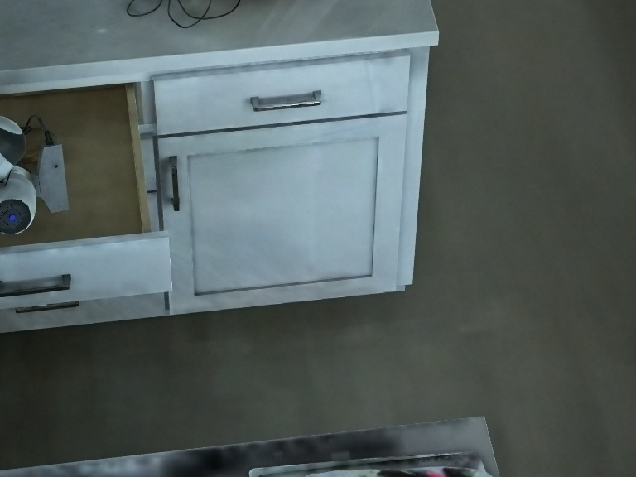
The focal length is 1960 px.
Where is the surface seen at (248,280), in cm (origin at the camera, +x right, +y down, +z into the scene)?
(-15.8, 9.6, 448.8)

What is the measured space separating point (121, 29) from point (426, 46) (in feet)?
2.055

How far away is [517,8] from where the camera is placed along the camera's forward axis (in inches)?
213.59

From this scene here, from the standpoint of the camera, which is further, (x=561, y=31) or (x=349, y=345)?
(x=561, y=31)

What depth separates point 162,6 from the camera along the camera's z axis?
400.4 centimetres

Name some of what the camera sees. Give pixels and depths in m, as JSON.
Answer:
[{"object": "drawer", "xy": [352, 96], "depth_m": 4.088}]

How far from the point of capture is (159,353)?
459.8 centimetres

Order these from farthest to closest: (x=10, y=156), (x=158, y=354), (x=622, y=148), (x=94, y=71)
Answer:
(x=622, y=148), (x=158, y=354), (x=94, y=71), (x=10, y=156)

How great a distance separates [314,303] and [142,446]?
0.574m

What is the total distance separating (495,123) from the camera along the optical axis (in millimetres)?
5122

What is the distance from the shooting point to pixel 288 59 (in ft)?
13.156

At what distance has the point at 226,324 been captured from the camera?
15.287ft

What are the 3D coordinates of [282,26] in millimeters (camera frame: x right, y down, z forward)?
(-71, -428, 3966)

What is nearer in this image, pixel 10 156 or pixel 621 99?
pixel 10 156

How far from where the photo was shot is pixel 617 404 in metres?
4.513

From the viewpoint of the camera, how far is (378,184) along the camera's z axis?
429.9cm

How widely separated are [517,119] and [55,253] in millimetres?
1810

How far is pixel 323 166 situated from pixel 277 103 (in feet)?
0.764
